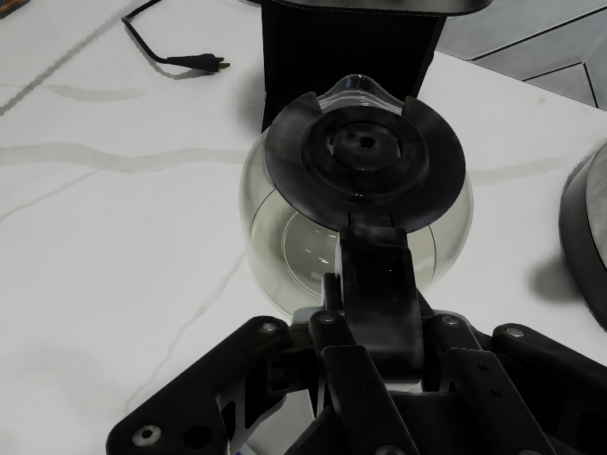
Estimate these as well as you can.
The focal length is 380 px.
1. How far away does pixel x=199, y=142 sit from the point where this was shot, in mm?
That's 377 mm.
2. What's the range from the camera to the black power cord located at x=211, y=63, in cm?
Approximately 41.9 cm.
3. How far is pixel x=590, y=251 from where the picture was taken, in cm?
I'd estimate 29.4 cm.
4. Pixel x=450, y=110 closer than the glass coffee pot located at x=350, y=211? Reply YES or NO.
NO
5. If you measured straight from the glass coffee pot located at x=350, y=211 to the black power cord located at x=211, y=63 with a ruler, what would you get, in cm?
About 33.1 cm.
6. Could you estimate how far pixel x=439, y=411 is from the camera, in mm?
The depth is 87 mm.
